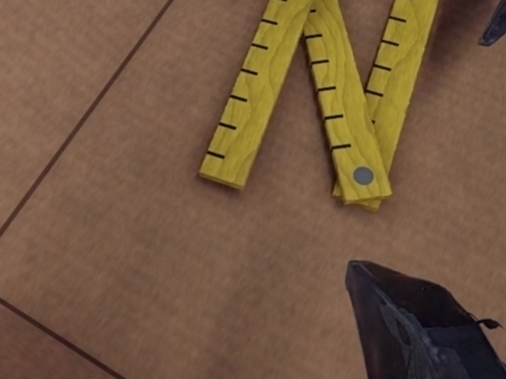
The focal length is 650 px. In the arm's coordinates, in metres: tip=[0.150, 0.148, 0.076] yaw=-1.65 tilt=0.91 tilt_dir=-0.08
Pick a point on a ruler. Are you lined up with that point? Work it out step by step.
Ruler: at (374, 121)
Spot straight below the gripper: (178, 348)
Error right in the image ≈ 0.071 m
Error up in the image ≈ 0.079 m
Image right, in the arm's axes = (cos(yaw), sin(yaw)) = (cos(-1.65), sin(-1.65)) = (-0.079, -0.997)
Image up, in the arm's axes = (-sin(yaw), cos(yaw)) = (0.997, -0.079)
Move = error right × image right + error up × image up = 0.071 × (-0.079, -0.997) + 0.079 × (0.997, -0.079) = (0.073, -0.077) m
Target = tip + move = (0.150, 0.148) + (0.073, -0.077) = (0.223, 0.071) m
Length of the move = √(0.073² + (-0.077)²) = 0.106 m
Lined up (within 0.02 m)? 0.106 ≥ 0.02, so no
